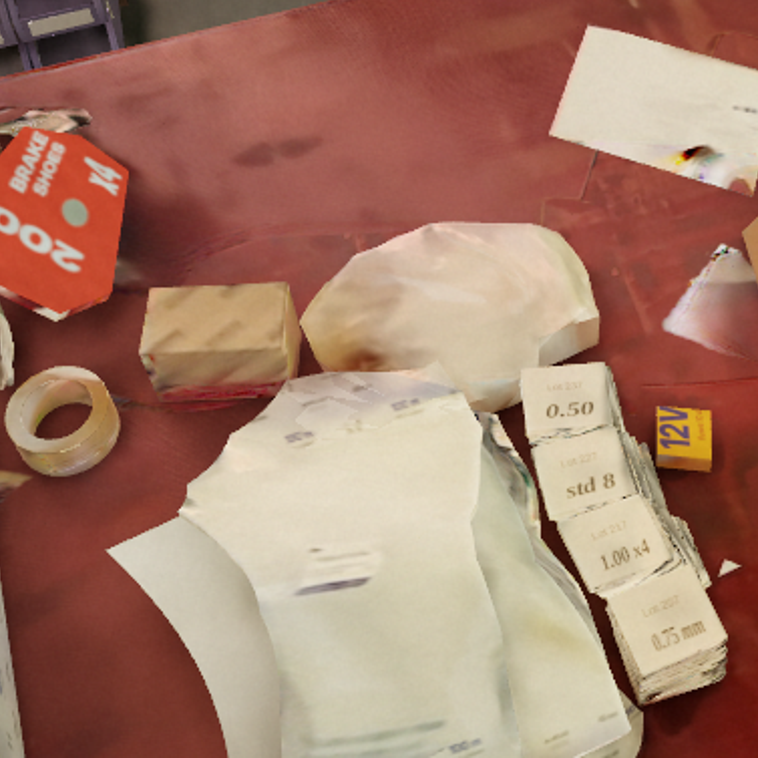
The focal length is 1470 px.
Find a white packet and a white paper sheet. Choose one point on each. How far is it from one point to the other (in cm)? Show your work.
White packet: at (616, 557), depth ≈ 142.6 cm
White paper sheet: at (684, 99), depth ≈ 192.0 cm
Gap in the image plane ≈ 51.9 cm
Depth gap = 192.0 - 142.6 = 49.4 cm
Straight-line distance = √(gap in the image plane² + depth gap²) = √(51.9² + 49.4²) = 71.7 cm
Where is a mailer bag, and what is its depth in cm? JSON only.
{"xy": [340, 473], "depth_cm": 142.2}
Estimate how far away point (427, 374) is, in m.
1.523
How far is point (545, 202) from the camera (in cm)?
182.8
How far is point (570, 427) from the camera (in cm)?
151.2
